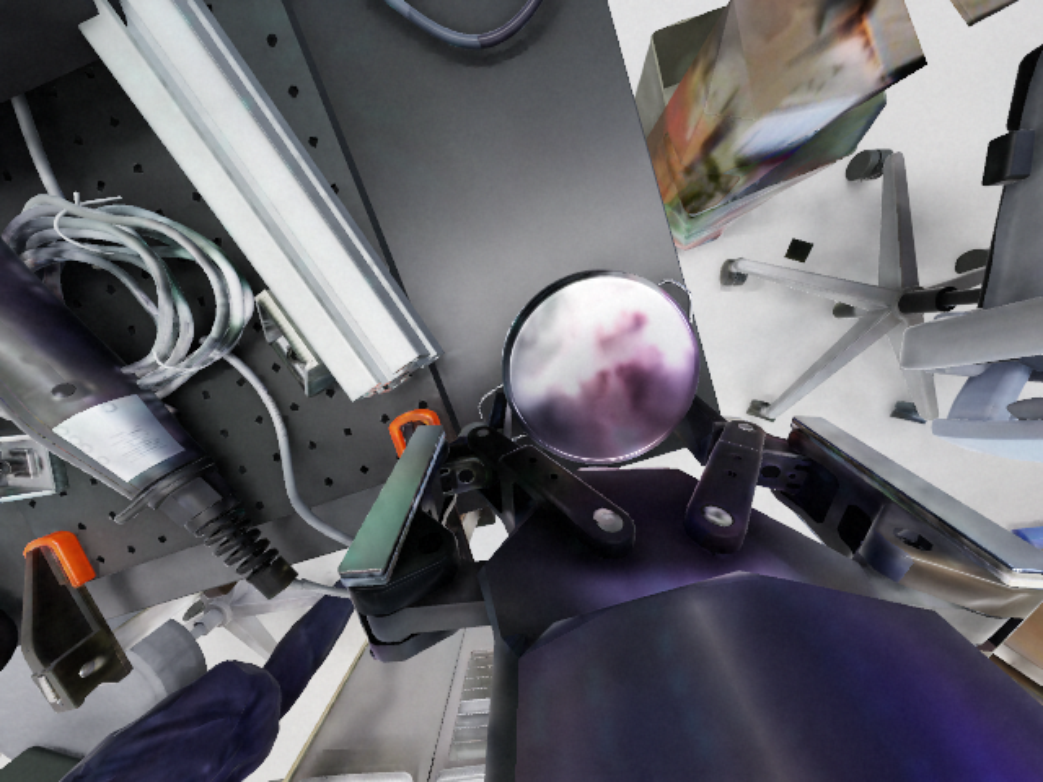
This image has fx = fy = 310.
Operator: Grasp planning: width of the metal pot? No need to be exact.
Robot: 0.08 metres.
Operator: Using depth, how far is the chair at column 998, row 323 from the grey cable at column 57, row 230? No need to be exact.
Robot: 0.77 metres.
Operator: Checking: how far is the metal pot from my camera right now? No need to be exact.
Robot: 0.13 metres.
